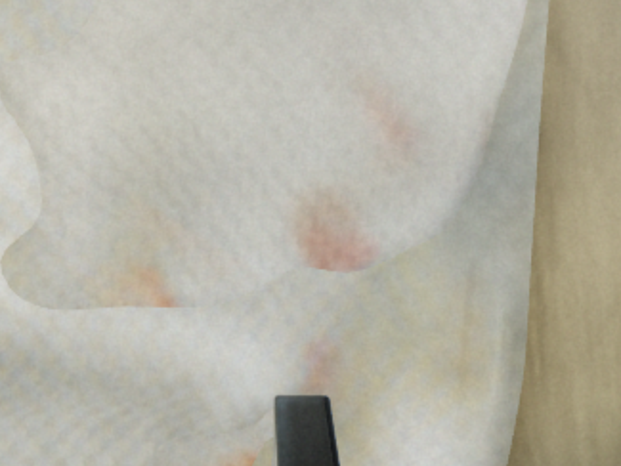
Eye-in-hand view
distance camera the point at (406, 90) 26.4 centimetres
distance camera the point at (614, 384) 29.9 centimetres
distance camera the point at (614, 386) 29.9 centimetres
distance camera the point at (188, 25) 25.2 centimetres
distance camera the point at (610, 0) 27.3 centimetres
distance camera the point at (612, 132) 28.2 centimetres
